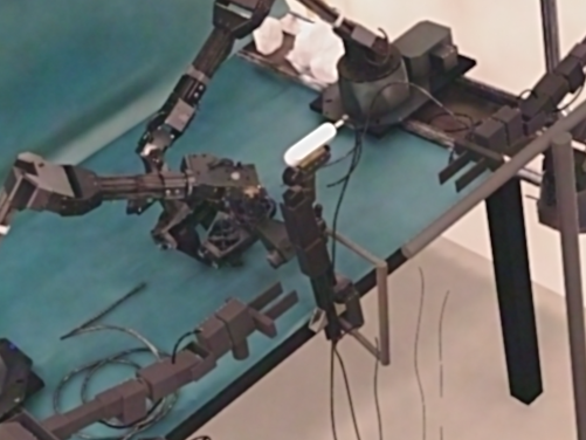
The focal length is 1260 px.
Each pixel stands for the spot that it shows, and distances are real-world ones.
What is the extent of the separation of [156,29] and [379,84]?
493 millimetres

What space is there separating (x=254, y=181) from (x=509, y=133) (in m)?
0.388

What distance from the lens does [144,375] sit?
1582 mm

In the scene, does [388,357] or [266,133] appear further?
[266,133]

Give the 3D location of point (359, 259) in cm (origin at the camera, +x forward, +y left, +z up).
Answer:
(209.1, -10.9, -6.5)

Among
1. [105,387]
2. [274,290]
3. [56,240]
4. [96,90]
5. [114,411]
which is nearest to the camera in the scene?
[114,411]

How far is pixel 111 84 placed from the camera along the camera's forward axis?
249.4cm

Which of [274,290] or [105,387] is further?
[105,387]

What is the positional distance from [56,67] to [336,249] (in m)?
0.678

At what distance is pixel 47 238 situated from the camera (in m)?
2.309

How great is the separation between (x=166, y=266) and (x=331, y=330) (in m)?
0.374

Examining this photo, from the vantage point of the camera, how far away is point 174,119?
6.730ft

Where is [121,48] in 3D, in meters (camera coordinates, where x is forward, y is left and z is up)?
(2.478, 0.338, 0.336)

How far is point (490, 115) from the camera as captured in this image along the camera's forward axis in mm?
2325

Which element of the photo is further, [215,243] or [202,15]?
[202,15]

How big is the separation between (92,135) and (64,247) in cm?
30.8

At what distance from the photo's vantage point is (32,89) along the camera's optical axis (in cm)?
237.2

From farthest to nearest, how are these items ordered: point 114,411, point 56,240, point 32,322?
point 56,240 > point 32,322 > point 114,411

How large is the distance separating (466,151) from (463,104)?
52.6cm

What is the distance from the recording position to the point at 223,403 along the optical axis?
6.324 ft

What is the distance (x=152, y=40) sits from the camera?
2.523 metres

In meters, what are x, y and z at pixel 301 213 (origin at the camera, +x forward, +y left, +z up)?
(1.854, -0.012, 0.009)

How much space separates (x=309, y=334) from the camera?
2.006m
